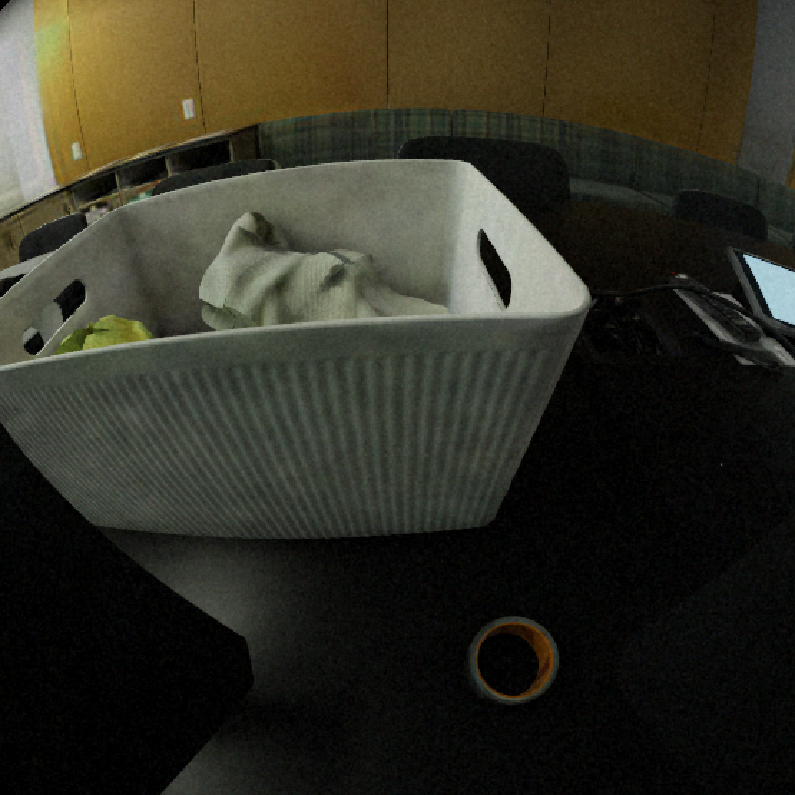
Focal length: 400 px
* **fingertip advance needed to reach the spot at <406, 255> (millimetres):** 309
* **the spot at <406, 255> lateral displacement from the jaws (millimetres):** left: 31
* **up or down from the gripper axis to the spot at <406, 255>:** up
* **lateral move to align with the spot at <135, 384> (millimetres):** left: 116
